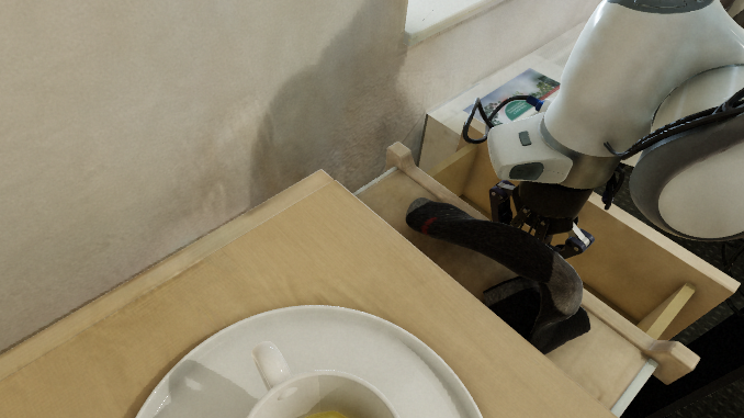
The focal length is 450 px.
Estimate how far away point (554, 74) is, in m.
0.863
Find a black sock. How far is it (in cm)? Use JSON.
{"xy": [542, 302], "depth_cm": 39.9}
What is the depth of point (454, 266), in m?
0.489
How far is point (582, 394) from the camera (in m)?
0.371
